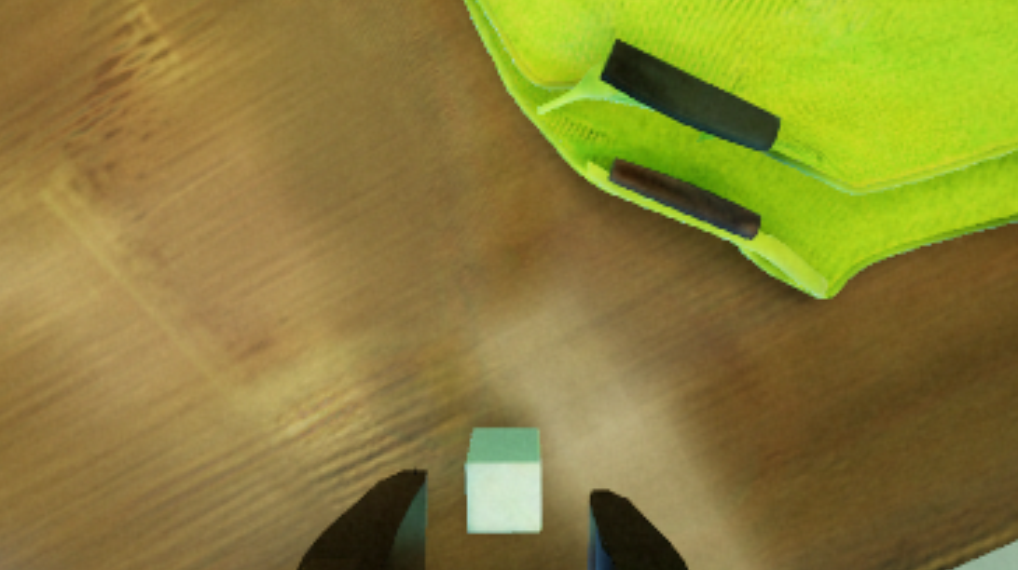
Q: Give me the range from the camera to the small cube. Give it in meters.
A: 0.156 metres
Q: Set the gripper width for the small cube: how wide is it, in meters?
A: 0.022 metres
